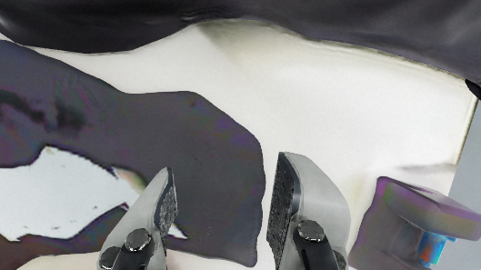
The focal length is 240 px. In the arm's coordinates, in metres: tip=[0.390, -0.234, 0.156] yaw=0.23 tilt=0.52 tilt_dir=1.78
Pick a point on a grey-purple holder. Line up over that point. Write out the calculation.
Grey-purple holder: at (416, 219)
Spot straight below the gripper: (223, 140)
Offset right in the picture ≈ 0.195 m
Offset up in the picture ≈ -0.074 m
Picture right, in the arm's axes = (cos(yaw), sin(yaw)) = (cos(0.23), sin(0.23)) = (0.974, 0.228)
Picture up, in the arm's axes = (-sin(yaw), cos(yaw)) = (-0.228, 0.974)
Move = offset right × picture right + offset up × picture up = 0.195 × (0.974, 0.228) + (-0.074) × (-0.228, 0.974) = (0.207, -0.028) m
New position = tip + move = (0.390, -0.234) + (0.207, -0.028) = (0.597, -0.262) m
Distance to move = √(0.207² + (-0.028)²) = 0.209 m
Already lined up (within 0.02 m)? 0.209 ≥ 0.02, so no
